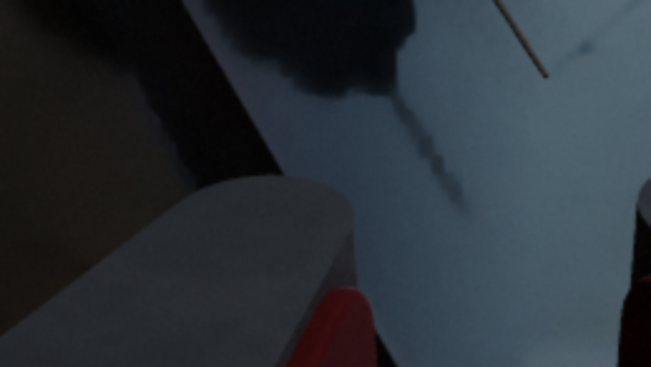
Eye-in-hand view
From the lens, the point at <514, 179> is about 19.2 centimeters away.
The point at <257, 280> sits 10.1 centimeters from the camera.
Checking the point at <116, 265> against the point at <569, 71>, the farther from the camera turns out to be the point at <569, 71>.
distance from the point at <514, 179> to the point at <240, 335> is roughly 10.8 centimeters
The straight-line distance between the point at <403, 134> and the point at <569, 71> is 3.1 centimeters.
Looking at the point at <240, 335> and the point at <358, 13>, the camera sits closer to the point at <240, 335>.
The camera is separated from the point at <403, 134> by 19.6 centimeters.
